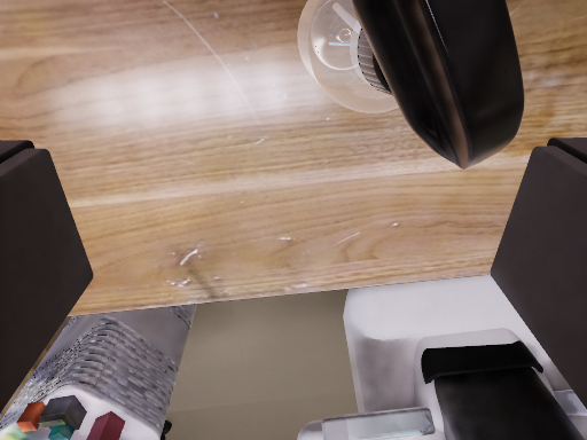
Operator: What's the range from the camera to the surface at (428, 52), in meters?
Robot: The camera is 0.084 m from the surface at (428, 52).
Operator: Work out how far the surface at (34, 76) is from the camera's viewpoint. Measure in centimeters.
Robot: The depth is 24.3 cm.
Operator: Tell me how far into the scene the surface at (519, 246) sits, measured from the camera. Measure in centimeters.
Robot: Roughly 6.4 cm from the viewpoint.
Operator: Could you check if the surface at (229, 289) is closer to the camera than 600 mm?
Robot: Yes
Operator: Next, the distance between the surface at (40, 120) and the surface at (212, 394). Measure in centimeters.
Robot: 168.8 cm or so.
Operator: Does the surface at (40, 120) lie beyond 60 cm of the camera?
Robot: No
